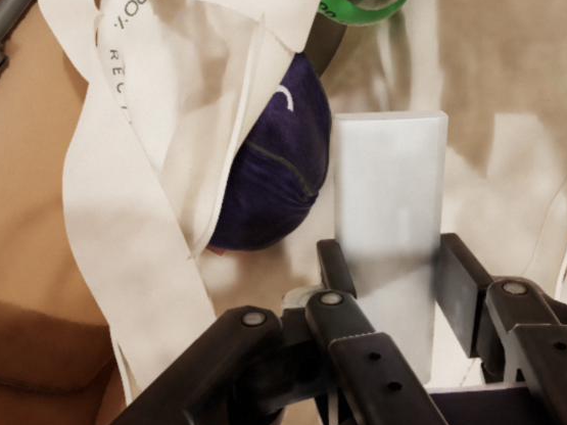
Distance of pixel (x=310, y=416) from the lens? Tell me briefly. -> Roughly 12.5 inches from the viewpoint.
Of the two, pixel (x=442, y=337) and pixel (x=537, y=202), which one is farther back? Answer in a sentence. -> Pixel (x=442, y=337) is the more distant one.
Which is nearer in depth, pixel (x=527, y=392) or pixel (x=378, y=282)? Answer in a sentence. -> Pixel (x=527, y=392) sits closer.
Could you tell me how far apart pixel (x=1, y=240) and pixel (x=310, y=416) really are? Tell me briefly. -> ~12.1 inches
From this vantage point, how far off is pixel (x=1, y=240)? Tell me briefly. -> Estimated at 18.0 inches.
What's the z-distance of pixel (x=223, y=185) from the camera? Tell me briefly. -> About 6.0 inches from the camera.
